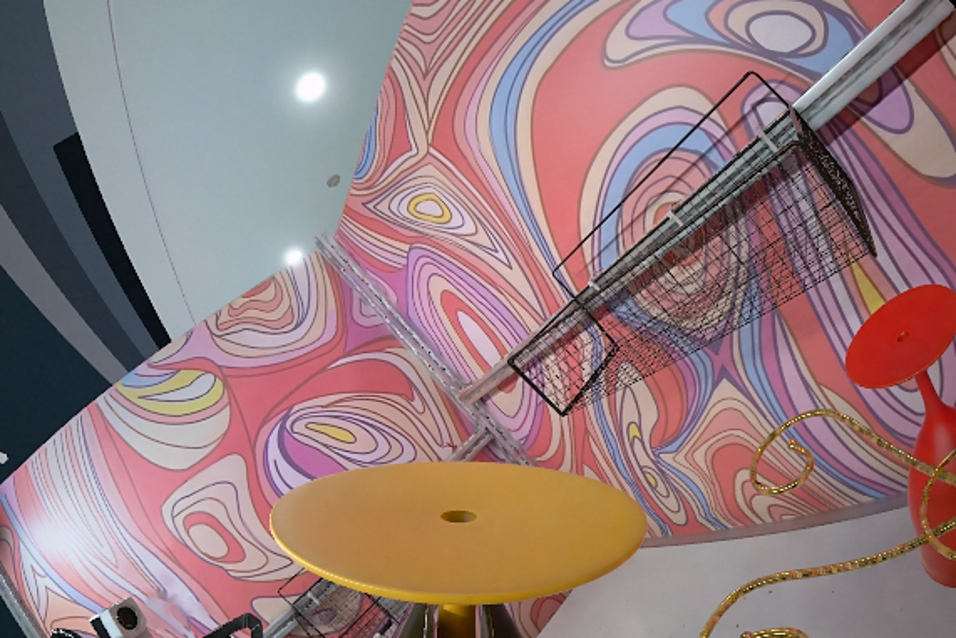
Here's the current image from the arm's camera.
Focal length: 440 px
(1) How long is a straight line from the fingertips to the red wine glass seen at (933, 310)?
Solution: Roughly 24.4 centimetres.
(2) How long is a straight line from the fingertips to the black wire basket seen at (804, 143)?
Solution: Roughly 27.6 centimetres.
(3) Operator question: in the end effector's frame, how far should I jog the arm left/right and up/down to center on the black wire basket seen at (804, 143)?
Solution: Right: 19.1 centimetres / up: 14.8 centimetres.
